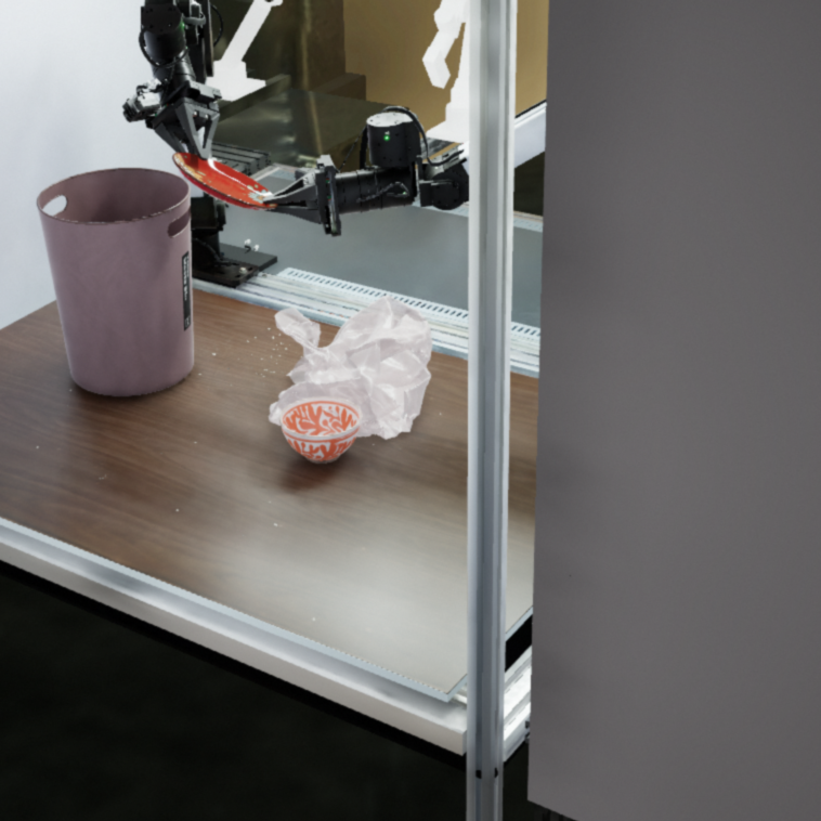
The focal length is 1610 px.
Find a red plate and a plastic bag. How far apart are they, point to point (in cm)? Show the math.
Red plate: at (239, 191), depth ≈ 224.1 cm
Plastic bag: at (382, 340), depth ≈ 229.8 cm
Offset across the image ≈ 29.0 cm
Depth offset = 229.8 - 224.1 = 5.7 cm
Straight-line distance = √(offset across the image² + depth offset²) = √(29.0² + 5.7²) = 29.6 cm
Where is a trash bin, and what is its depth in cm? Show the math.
Location: (107, 272)
Edges: (113, 167), (118, 396)
Size in the image = √((118 - 113)² + (396 - 167)²) = 229 px
Real size ≈ 35.2 cm
Depth = focal length × real size / size in the image = 1610 × 35.2 / 229 = 247.5 cm
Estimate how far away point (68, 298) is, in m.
2.35
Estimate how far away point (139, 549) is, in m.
2.04
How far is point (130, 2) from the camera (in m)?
2.79
